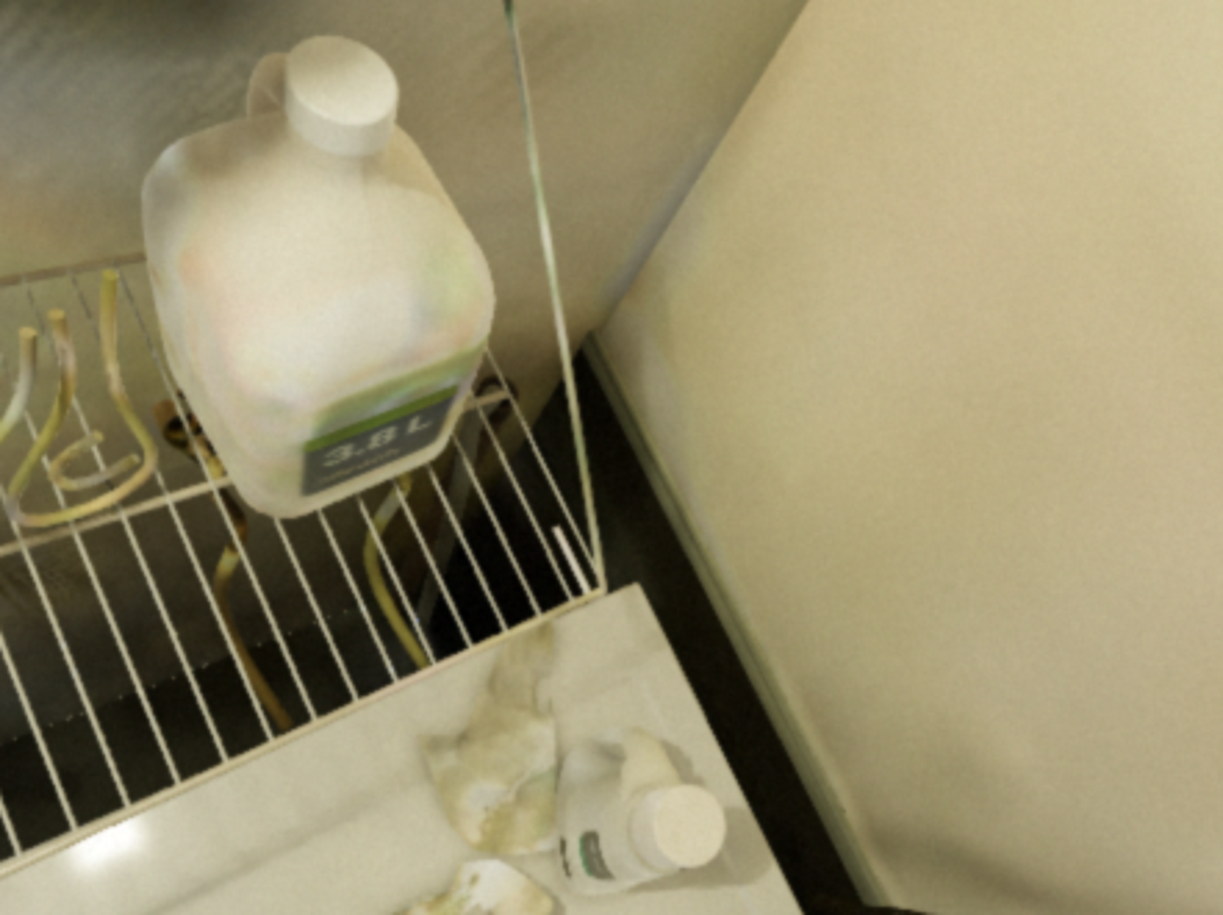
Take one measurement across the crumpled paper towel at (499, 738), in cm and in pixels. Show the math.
Real span ≈ 12.6 cm
Endpoints: (418, 742), (554, 736)
Span in pixels = √((554 - 418)² + (742 - 736)²) = 136 px
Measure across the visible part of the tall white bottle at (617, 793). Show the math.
Real span ≈ 13.2 cm
Endpoints: (615, 727), (620, 889)
Span in pixels = √((620 - 615)² + (889 - 727)²) = 162 px
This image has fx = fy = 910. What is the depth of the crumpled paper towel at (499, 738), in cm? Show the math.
Depth = focal length · real span / span in pixels = 910 · 12.6 / 136 = 84.3 cm
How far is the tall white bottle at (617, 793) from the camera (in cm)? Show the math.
Depth = focal length · real span / span in pixels = 910 · 13.2 / 162 = 74.1 cm
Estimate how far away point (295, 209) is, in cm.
38.1
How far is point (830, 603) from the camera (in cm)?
88.6
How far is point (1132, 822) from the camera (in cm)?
67.4
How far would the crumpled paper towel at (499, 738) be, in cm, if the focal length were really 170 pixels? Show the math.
Depth = focal length · real span / span in pixels = 170 · 12.6 / 136 = 15.8 cm
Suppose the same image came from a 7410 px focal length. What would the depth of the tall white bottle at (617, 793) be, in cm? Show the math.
Depth = focal length · real span / span in pixels = 7410 · 13.2 / 162 = 603.8 cm
